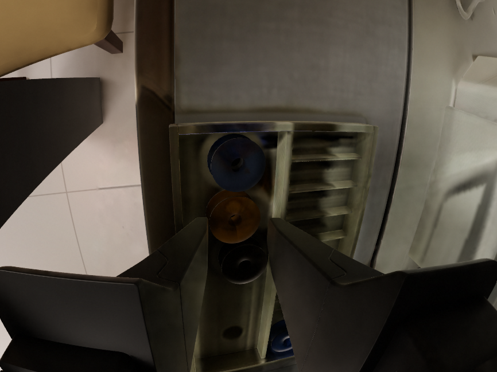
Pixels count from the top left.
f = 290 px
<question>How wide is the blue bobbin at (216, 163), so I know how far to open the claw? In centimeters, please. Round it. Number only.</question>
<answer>2</answer>
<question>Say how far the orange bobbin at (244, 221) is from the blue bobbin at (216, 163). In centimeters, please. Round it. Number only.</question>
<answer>3</answer>
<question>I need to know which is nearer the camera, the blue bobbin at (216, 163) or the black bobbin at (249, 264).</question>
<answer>blue bobbin</answer>
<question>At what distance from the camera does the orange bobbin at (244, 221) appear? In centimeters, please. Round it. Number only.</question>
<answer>12</answer>
